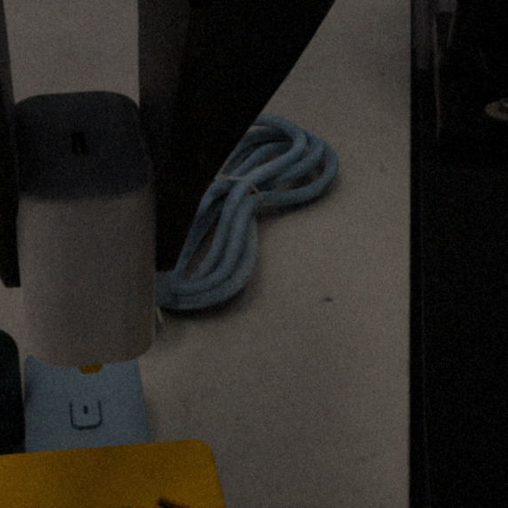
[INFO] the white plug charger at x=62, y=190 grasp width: 3 cm.
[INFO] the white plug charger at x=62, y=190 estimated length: 6 cm.
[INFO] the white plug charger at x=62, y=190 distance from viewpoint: 18 cm.
